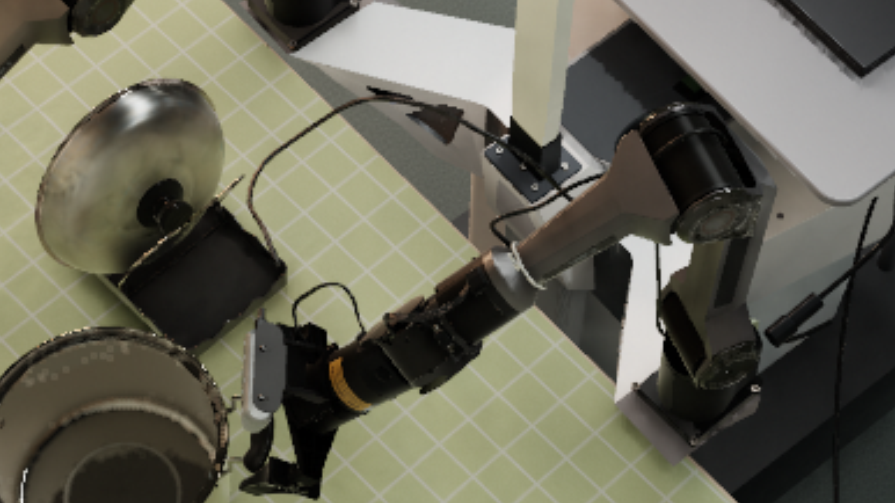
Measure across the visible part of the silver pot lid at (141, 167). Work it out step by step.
Real size ≈ 21.4 cm
Endpoints: (51, 259), (210, 99)
Size in pixels = √((210 − 51)² + (259 − 99)²) = 226 px
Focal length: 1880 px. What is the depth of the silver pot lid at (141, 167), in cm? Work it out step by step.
Depth = focal length × real size ÷ size in pixels = 1880 × 21.4 ÷ 226 = 178.0 cm
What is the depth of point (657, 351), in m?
1.86
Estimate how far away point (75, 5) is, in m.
1.65
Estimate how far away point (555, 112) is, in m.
1.82
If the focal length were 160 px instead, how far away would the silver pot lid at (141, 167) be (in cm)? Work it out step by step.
Depth = focal length × real size ÷ size in pixels = 160 × 21.4 ÷ 226 = 15.2 cm
